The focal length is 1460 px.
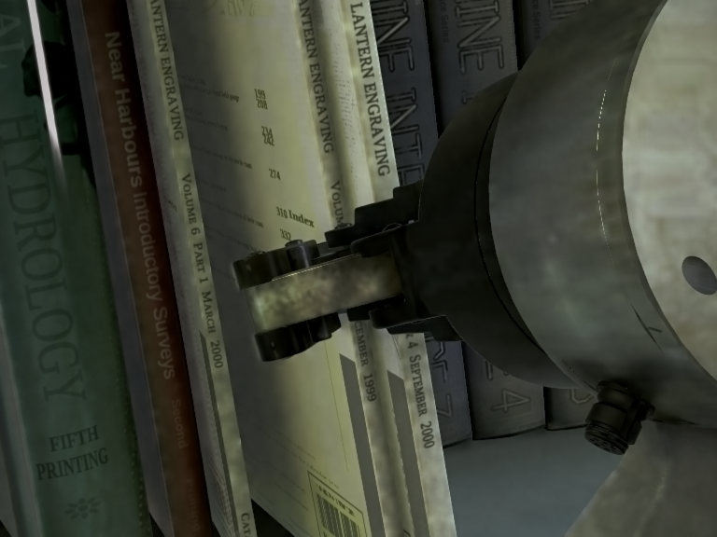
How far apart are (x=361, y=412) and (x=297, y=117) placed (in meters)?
0.094

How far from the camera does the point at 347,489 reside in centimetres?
48.6

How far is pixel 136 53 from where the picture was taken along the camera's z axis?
504 mm

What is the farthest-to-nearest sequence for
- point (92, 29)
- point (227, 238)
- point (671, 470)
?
point (227, 238) > point (92, 29) > point (671, 470)

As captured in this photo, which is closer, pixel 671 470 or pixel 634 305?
pixel 634 305

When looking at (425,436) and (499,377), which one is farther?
(499,377)

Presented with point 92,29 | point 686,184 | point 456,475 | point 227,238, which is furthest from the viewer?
point 456,475

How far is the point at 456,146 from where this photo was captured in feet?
1.019

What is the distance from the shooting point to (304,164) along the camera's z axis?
442 mm

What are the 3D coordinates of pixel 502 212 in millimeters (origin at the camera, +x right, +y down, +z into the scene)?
(26, -10, 268)

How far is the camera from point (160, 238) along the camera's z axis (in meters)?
0.514

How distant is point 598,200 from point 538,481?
1.248ft

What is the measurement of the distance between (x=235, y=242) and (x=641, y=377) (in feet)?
0.937

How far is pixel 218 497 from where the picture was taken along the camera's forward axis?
1.771 ft

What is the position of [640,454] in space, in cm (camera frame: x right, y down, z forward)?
(5.6, 3.7, 28.8)

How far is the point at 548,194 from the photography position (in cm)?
25.2

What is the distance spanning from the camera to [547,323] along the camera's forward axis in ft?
0.874

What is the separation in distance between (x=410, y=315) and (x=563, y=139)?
93 millimetres

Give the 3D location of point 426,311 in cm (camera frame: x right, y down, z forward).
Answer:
(1.5, 1.0, 32.8)

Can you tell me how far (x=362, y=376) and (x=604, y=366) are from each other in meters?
0.193

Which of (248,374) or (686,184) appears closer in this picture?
(686,184)

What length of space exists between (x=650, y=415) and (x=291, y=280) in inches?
4.16

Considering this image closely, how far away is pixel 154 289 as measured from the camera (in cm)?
51.5
